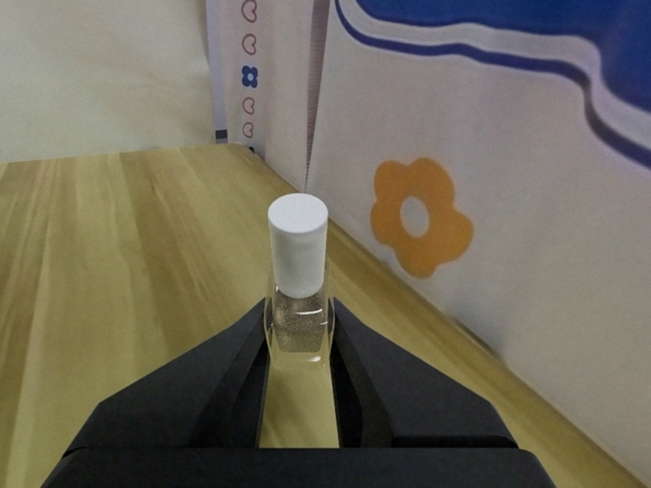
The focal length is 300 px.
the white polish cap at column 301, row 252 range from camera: 7.8 cm.
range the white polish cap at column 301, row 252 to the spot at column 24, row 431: 19.9 cm.
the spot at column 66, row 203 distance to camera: 32.8 cm.
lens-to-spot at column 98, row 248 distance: 27.3 cm.
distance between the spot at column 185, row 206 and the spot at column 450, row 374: 32.8 cm.
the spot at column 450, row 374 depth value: 21.8 cm.
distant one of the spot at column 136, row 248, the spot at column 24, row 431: The spot at column 136, row 248.
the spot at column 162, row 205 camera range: 35.1 cm.
